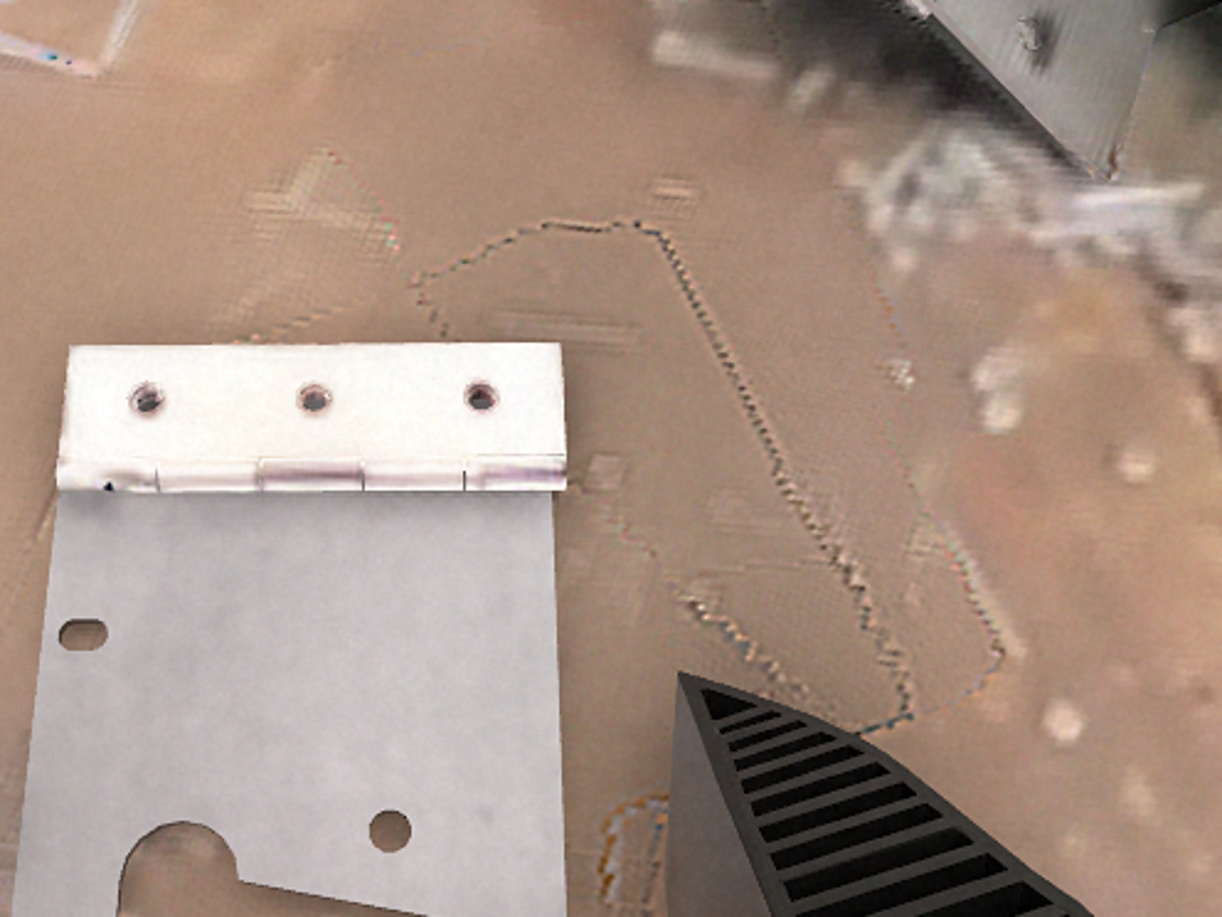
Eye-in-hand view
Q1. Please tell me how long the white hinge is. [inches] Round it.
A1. The longest measurement of the white hinge is around 2 in.

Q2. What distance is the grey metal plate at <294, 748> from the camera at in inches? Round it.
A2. The distance from the camera to the grey metal plate at <294, 748> is 6 in.

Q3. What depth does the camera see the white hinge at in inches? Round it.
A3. The white hinge sits 7 in from the camera.

